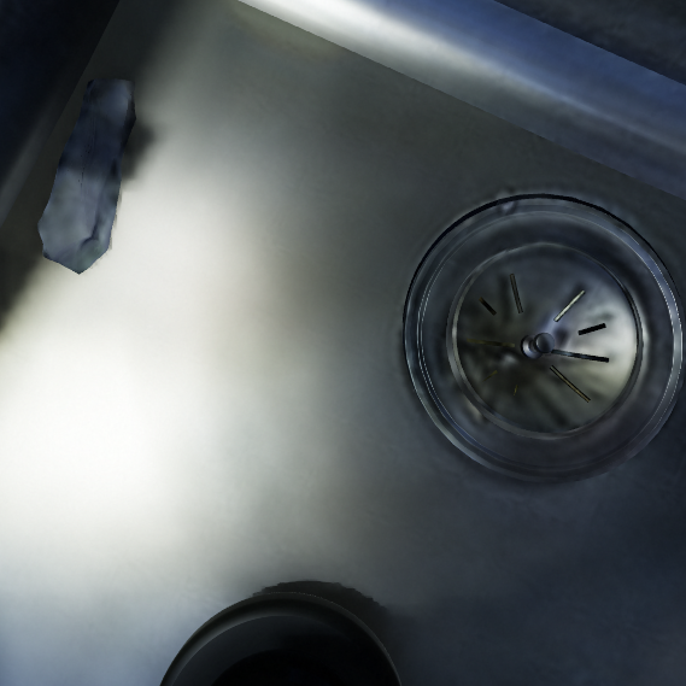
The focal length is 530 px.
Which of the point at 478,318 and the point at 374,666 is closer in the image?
the point at 374,666

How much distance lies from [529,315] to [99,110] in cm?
20.5

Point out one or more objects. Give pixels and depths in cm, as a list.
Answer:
- small elongated grey-white chunk [75, 226]: 21.7 cm
- sink strainer [581, 358]: 23.6 cm

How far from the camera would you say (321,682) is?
0.607 feet

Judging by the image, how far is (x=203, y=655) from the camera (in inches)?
6.92

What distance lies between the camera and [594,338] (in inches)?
9.34

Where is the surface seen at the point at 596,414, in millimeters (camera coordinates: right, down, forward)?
(110, 31, 226)

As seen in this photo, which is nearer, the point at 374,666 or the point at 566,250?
the point at 374,666

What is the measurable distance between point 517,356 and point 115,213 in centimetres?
18.6

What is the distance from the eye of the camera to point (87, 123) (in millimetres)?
225

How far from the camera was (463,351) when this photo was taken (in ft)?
0.755

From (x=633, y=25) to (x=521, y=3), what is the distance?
4.4cm

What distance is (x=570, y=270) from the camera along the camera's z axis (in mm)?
238

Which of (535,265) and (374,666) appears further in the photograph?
(535,265)

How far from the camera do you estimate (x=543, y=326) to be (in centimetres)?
24.1

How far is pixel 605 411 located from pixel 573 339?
0.035m

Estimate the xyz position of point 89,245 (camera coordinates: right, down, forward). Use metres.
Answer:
(-0.104, -0.040, 0.221)

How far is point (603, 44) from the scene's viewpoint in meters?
0.222
